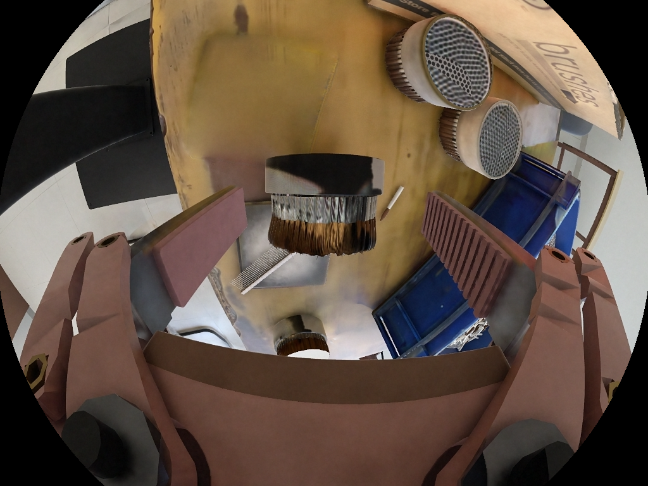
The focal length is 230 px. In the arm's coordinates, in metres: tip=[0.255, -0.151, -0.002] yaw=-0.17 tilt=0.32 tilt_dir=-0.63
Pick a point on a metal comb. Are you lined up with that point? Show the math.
Metal comb: at (251, 285)
Where the gripper would land: (326, 185)
Gap right in the image ≈ -0.070 m
Gap up in the image ≈ -0.136 m
Image right, in the arm's axes = (cos(yaw), sin(yaw)) = (cos(-0.17), sin(-0.17)) = (0.986, -0.169)
Image up, in the arm's axes = (-sin(yaw), cos(yaw)) = (0.169, 0.986)
Move = gap right × image right + gap up × image up = -0.070 × (0.986, -0.169) + (-0.136) × (0.169, 0.986) = (-0.092, -0.122) m
Target = tip + move = (0.255, -0.151) + (-0.092, -0.122) = (0.163, -0.273) m
Distance to move = √((-0.092)² + (-0.122)²) = 0.153 m
Lined up (within 0.02 m)? 0.153 ≥ 0.02, so no
